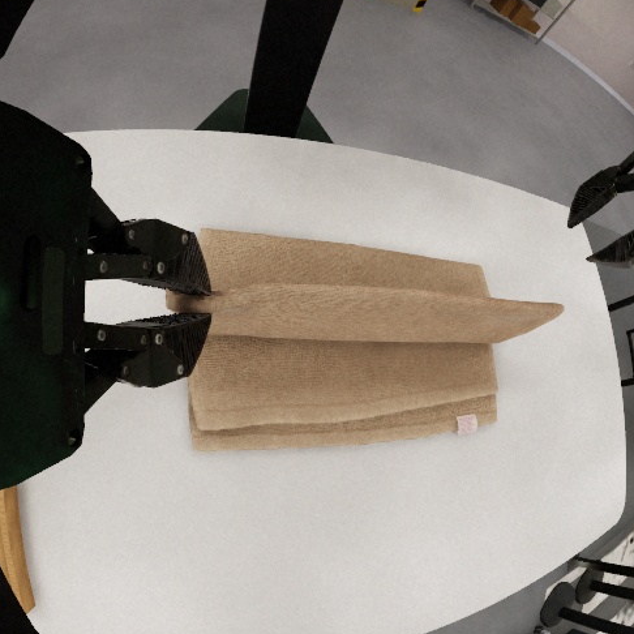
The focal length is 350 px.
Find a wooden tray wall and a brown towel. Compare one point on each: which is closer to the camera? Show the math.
Wooden tray wall: pixel (16, 555), depth ≈ 17.4 cm
Brown towel: pixel (384, 312), depth ≈ 25.5 cm
Comparison: 17.4 < 25.5
Closer: wooden tray wall
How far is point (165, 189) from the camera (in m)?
0.338
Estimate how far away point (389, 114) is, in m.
1.630
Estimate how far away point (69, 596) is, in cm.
18.7
